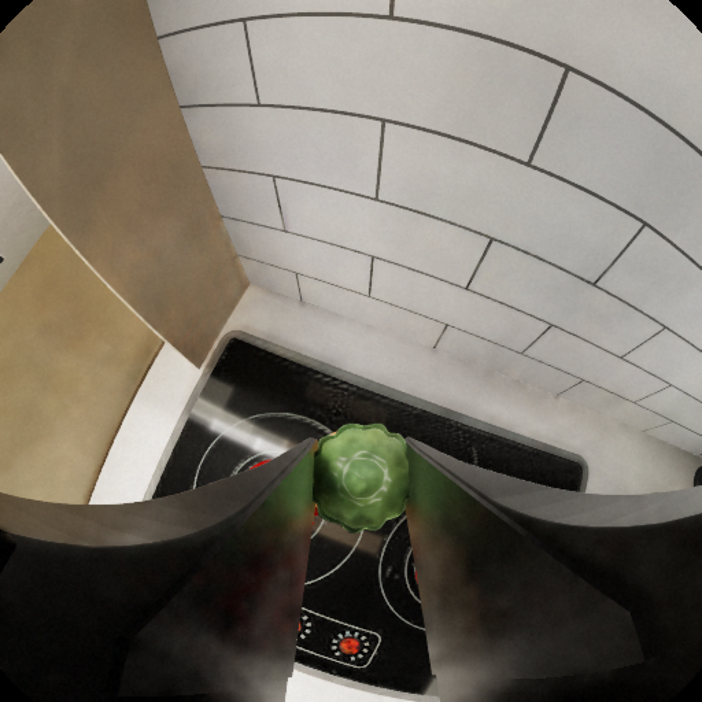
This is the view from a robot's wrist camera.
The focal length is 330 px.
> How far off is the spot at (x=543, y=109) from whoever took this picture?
2.5 inches.
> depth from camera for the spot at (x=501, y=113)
2.8 inches.
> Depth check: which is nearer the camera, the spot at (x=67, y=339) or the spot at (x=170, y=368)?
The spot at (x=67, y=339).
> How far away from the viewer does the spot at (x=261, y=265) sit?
8.2 inches.
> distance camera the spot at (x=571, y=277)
4.5 inches.
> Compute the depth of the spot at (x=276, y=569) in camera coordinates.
1.8 inches.
